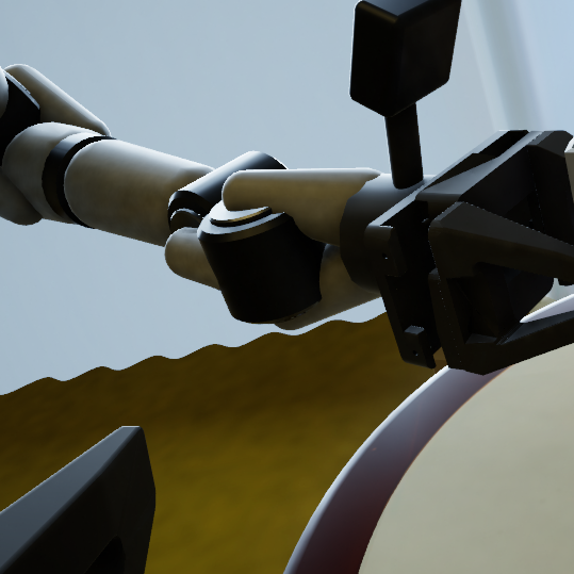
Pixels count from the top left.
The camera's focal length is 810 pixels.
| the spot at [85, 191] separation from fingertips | 44 cm |
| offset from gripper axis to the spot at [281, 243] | left: 4 cm; down: 9 cm |
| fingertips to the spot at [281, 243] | 26 cm |
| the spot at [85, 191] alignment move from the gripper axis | left: 18 cm; down: 13 cm |
